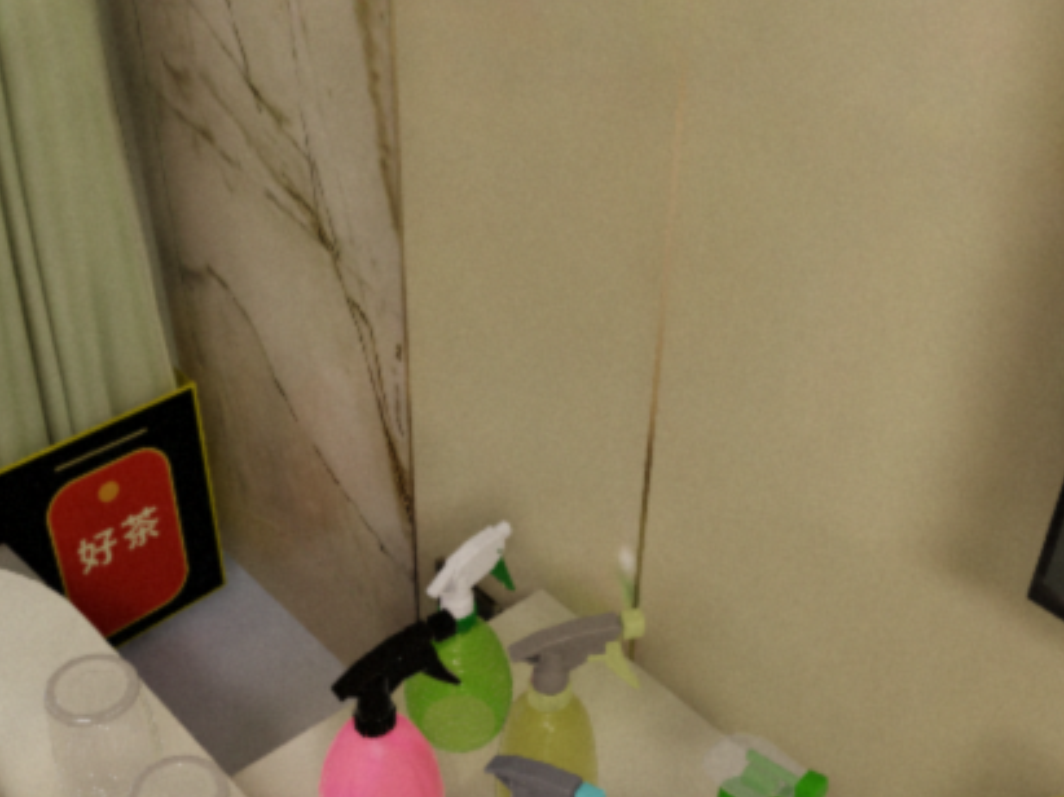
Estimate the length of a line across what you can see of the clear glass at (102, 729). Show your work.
Actual size ≈ 7.5 cm
Edge pixels: (52, 742), (152, 717)
Apparent size = √((152 − 52)² + (742 − 717)²) = 103 px
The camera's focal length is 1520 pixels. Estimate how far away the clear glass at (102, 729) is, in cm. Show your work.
Depth = focal length × actual size ÷ apparent size = 1520 × 7.5 ÷ 103 = 110.7 cm
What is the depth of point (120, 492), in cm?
171.0
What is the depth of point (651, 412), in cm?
112.3
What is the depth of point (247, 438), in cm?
174.2
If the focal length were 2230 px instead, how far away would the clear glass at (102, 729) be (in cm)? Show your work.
Depth = focal length × actual size ÷ apparent size = 2230 × 7.5 ÷ 103 = 162.4 cm
